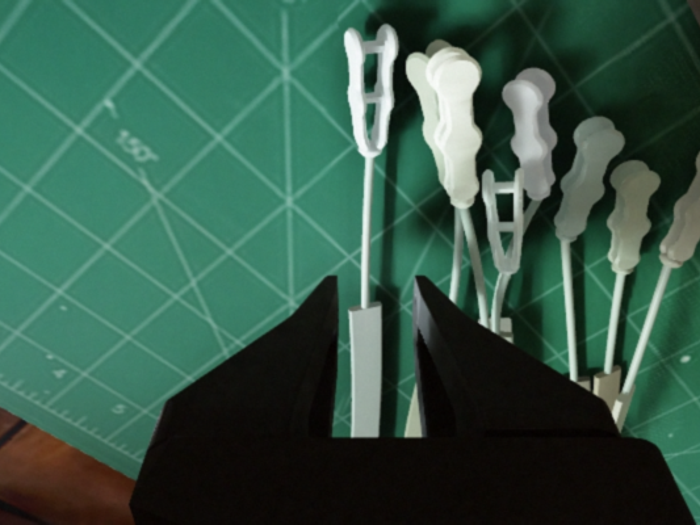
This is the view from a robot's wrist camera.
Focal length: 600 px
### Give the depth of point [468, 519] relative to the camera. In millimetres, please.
73 millimetres

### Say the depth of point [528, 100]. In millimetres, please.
138 millimetres

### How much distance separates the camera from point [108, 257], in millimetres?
179 millimetres

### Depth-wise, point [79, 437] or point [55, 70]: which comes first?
point [55, 70]

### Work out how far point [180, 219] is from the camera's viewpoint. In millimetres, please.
171 millimetres

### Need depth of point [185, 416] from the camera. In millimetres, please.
83 millimetres

